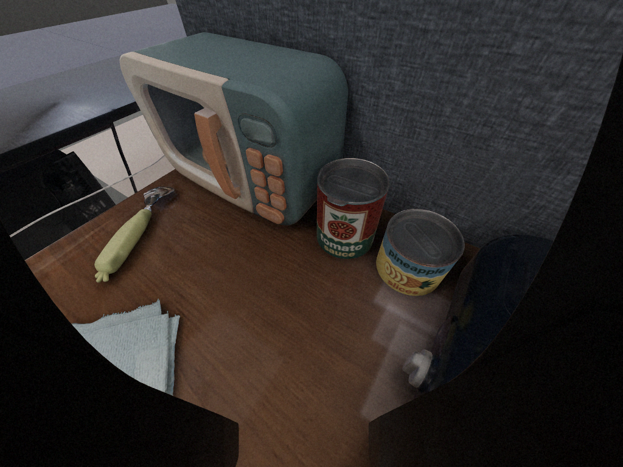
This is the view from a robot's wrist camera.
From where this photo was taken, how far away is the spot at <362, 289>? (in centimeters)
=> 25.1
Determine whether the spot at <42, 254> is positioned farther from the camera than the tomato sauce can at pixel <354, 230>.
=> Yes.
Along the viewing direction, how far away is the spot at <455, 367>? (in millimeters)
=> 166
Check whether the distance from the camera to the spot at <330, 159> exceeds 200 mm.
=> Yes.
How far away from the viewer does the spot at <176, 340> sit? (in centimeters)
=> 22.1
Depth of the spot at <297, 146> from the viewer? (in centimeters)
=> 21.3
